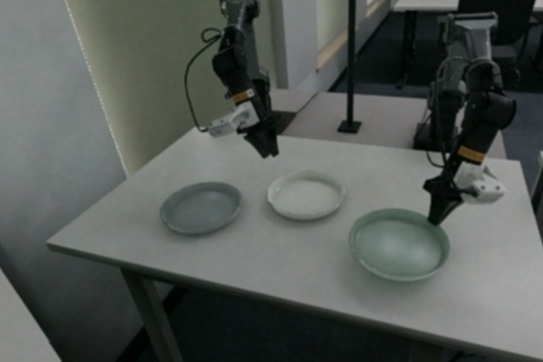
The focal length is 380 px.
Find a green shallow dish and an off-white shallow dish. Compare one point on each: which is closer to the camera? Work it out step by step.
Green shallow dish: pixel (382, 235), depth ≈ 75.1 cm
Off-white shallow dish: pixel (290, 195), depth ≈ 92.7 cm
Compare the depths: 75.1 < 92.7
Closer to the camera: green shallow dish
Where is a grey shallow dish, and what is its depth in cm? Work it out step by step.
Pixel: (184, 210)
Opposite edges: (161, 217), (241, 197)
Span in the image = √((241 − 161)² + (217 − 197)²) = 82 px
Physical span ≈ 18.4 cm
Depth = focal length × physical span ÷ span in the image = 380 × 18.4 ÷ 82 = 85.3 cm
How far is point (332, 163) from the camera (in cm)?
105.1
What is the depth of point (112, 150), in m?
1.18
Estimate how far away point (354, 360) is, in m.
1.34
